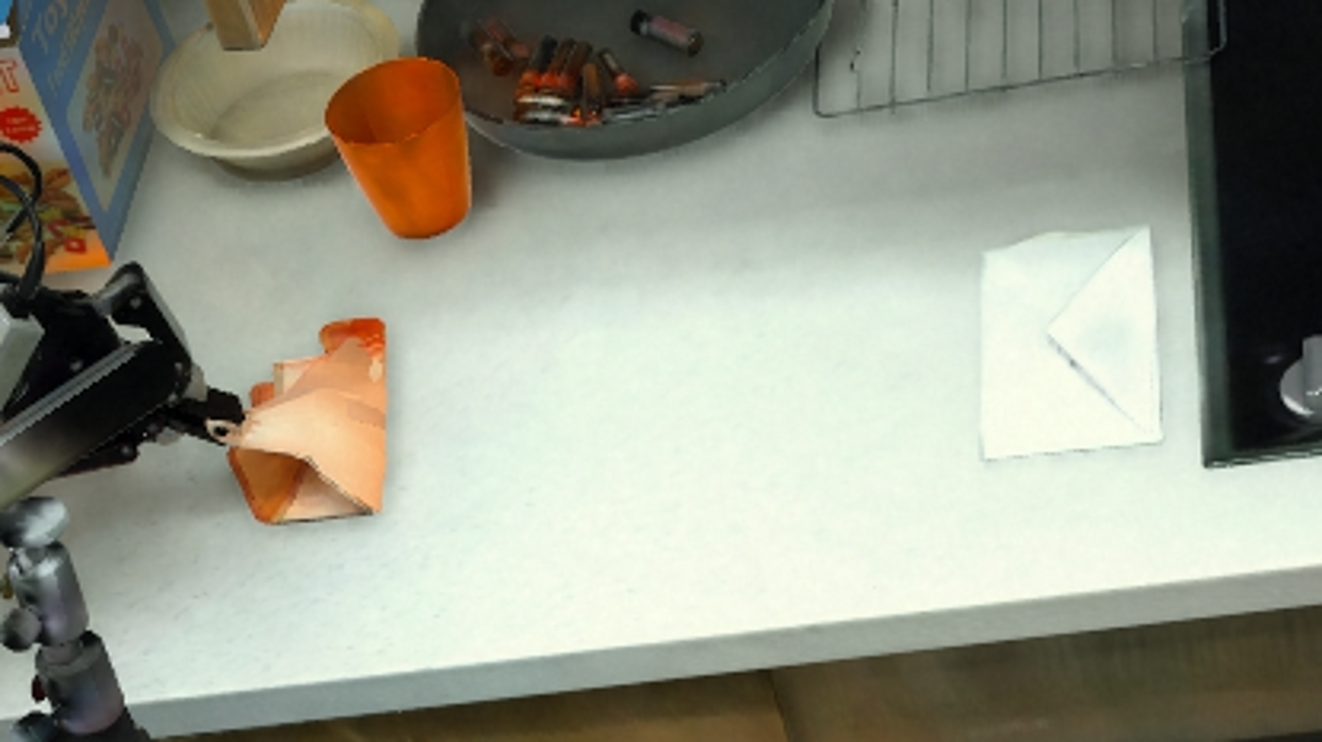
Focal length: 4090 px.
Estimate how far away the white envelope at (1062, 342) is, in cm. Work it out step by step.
Real size ≈ 9.2 cm
Opposite edges: (981, 348), (1159, 335)
Apparent size = sqrt((1159 - 981)^2 + (348 - 335)^2) = 178 px
Distance from the camera = focal length * real size / apparent size = 4090 * 9.2 / 178 = 211.4 cm
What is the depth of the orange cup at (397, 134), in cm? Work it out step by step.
Real size ≈ 10.1 cm
Opposite edges: (385, 60), (414, 238)
Apparent size = sqrt((414 - 385)^2 + (238 - 60)^2) = 180 px
Distance from the camera = focal length * real size / apparent size = 4090 * 10.1 / 180 = 229.5 cm
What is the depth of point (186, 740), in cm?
213.5
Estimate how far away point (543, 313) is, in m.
2.244
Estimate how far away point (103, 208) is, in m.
2.363
